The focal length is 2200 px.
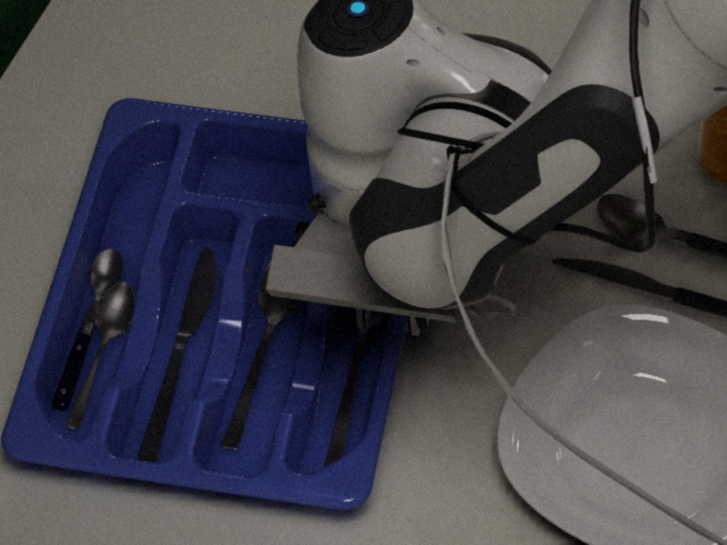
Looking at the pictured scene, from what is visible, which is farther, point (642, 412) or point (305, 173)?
point (305, 173)

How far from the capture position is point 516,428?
1.658 metres

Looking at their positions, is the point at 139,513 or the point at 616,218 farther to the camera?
the point at 616,218

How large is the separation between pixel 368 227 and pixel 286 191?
494 mm

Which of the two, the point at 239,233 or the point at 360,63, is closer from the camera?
the point at 360,63

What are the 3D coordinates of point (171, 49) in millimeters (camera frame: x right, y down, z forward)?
(-167, -195, 1927)

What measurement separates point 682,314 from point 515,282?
136mm

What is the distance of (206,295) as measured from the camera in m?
1.776

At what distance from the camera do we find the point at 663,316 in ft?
5.591

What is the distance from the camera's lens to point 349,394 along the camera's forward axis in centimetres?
171.4

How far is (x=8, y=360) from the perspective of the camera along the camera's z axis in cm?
175.7

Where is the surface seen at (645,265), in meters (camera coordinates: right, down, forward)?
(0.228, -0.006, 1.779)

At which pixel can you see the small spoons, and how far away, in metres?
[109,267], 1.795 metres

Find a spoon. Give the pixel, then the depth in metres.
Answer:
(278, 308), 1.768 metres

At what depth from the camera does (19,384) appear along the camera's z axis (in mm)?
1692

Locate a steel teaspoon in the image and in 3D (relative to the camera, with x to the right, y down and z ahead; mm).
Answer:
[110, 308], at (-203, 29, 1769)

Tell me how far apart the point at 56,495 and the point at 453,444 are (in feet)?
1.006

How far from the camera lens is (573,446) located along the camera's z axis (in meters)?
1.351

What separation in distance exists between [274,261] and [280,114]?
1.354 feet

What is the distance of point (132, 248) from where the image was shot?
1.810 meters
